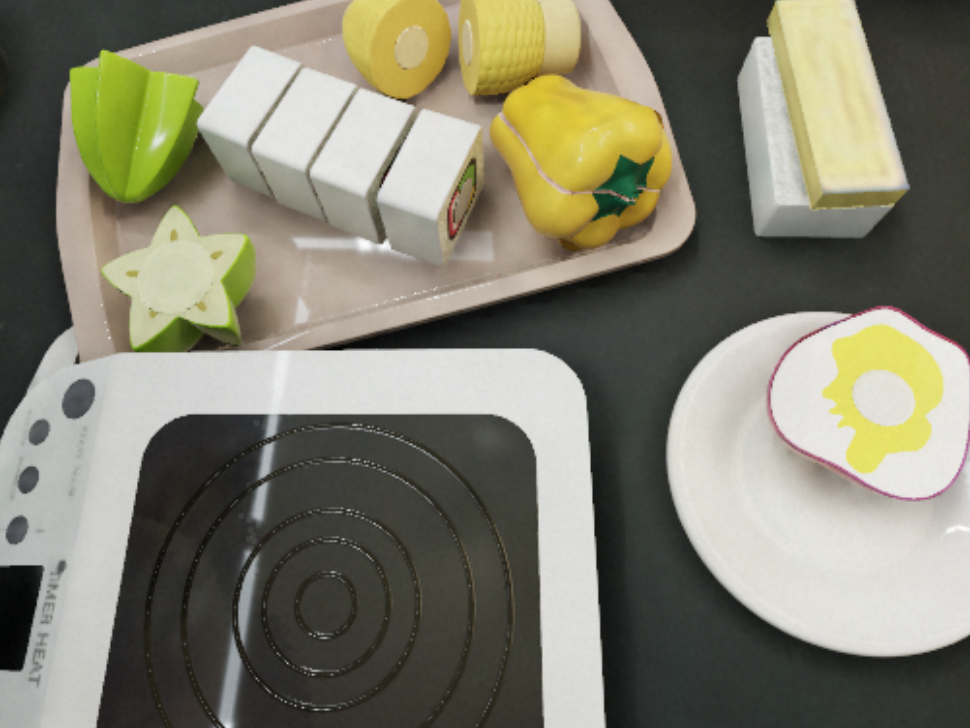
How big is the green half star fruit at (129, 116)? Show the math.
Actual span ~ 4.6 cm
Endpoints: (106, 191), (144, 68)
Apparent span = sqrt((144 - 106)**2 + (191 - 68)**2) = 129 px
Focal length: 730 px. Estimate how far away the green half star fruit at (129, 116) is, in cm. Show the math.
Distance = focal length * actual span / apparent span = 730 * 4.6 / 129 = 26.0 cm
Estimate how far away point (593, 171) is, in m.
0.219
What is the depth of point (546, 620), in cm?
18.6
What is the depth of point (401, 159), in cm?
23.5
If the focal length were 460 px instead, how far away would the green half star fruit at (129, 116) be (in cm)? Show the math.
Distance = focal length * actual span / apparent span = 460 * 4.6 / 129 = 16.4 cm
